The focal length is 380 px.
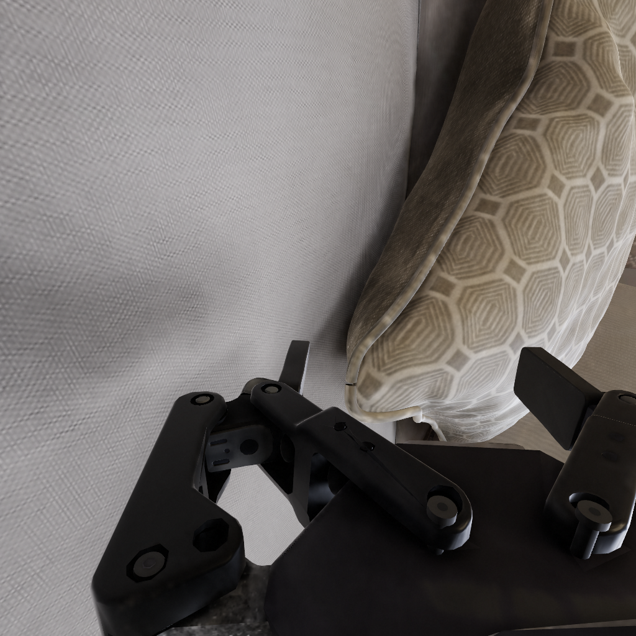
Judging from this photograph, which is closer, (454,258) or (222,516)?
(222,516)

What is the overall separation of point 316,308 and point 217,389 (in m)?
0.081

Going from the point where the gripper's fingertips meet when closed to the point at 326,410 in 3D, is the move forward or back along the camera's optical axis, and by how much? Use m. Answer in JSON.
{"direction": "back", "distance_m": 0.074}

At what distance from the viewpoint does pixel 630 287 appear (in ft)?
3.337

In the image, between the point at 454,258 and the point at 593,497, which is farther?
the point at 454,258

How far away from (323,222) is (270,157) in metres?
0.054

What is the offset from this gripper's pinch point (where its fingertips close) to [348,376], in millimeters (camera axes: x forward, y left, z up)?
(38, 22, -18)

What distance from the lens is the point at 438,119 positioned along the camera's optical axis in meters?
0.350

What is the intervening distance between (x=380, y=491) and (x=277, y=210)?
127 millimetres

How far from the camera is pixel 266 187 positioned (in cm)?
15.6

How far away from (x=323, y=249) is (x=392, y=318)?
5.4cm

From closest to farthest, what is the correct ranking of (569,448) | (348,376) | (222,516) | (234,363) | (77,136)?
(222,516)
(77,136)
(569,448)
(234,363)
(348,376)

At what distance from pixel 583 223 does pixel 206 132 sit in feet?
0.821

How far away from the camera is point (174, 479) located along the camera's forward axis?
7.7 cm

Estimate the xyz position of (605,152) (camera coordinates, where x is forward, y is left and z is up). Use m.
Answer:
(0.247, -0.188, 0.108)

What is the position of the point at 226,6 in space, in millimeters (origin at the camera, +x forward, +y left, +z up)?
(126, 31, 104)

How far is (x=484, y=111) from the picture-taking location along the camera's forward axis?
27.1 centimetres

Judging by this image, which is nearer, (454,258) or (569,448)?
(569,448)

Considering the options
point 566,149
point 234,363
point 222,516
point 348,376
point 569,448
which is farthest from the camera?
point 566,149

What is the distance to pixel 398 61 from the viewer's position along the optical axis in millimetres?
241

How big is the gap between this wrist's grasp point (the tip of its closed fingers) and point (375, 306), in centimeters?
6.2

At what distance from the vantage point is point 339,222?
216mm

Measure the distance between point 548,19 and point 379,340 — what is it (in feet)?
0.790

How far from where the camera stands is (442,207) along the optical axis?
0.807ft

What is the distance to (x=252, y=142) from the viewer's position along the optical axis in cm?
14.5

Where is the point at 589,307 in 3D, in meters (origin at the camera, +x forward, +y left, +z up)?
(0.326, -0.234, 0.009)

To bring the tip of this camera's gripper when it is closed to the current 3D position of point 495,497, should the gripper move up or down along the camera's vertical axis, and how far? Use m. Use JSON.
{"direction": "down", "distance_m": 0.022}
